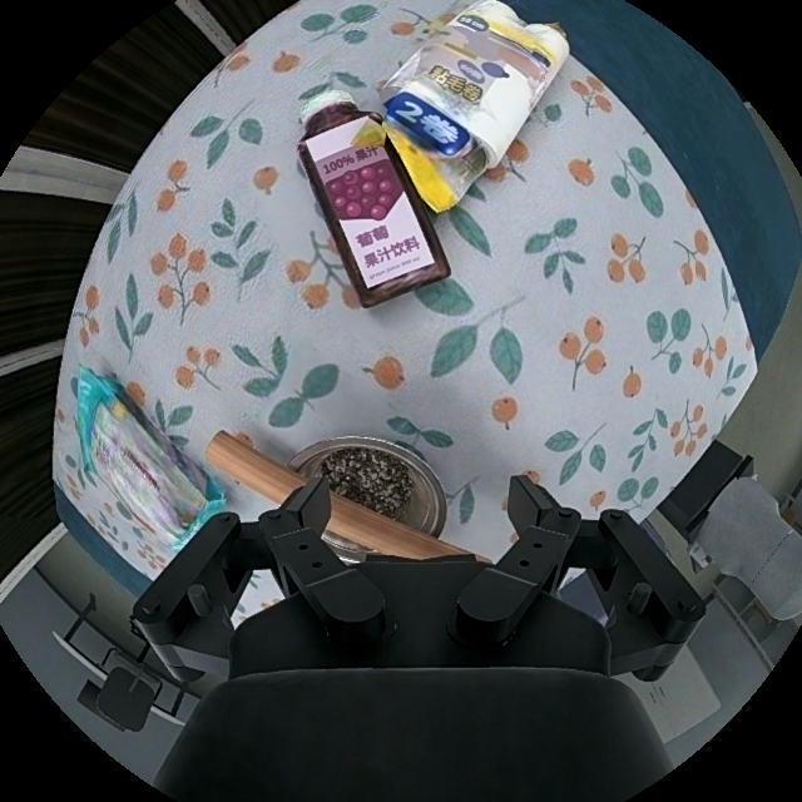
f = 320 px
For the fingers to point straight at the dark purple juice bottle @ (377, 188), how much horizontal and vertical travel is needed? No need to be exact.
Left: 2 cm, then up: 17 cm.
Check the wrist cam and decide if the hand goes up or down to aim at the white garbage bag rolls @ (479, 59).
Up.
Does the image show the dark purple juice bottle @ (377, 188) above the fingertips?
Yes.
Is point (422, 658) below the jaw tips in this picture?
Yes.
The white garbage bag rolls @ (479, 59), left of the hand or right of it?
Right.
